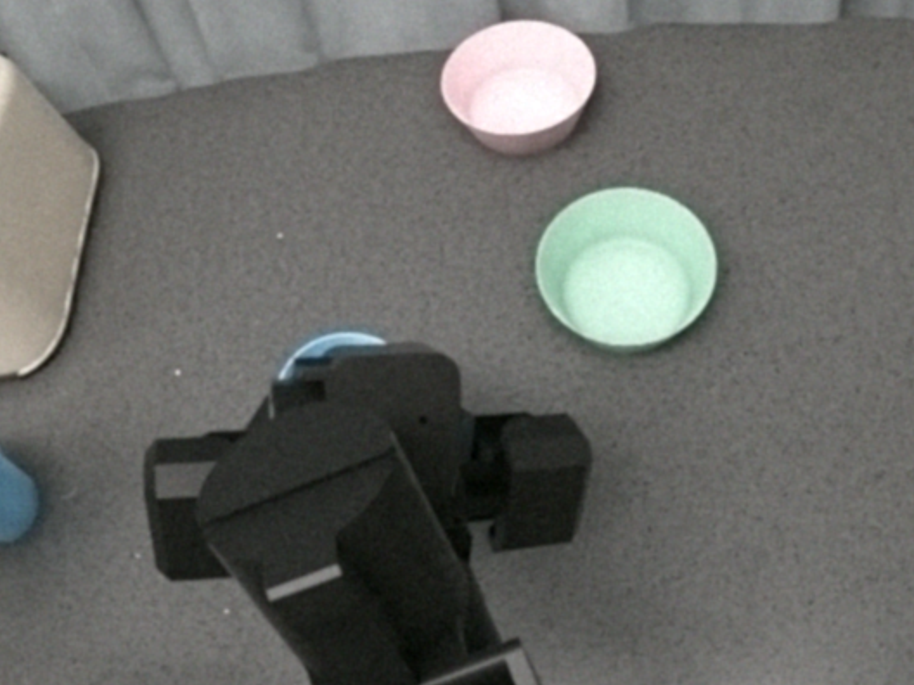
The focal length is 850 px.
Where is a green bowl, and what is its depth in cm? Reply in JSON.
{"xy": [632, 286], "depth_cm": 57.8}
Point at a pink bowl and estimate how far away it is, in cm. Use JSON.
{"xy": [508, 80], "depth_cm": 67.4}
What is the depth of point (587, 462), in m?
0.357
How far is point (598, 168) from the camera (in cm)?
62.8
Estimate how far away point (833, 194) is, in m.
0.591
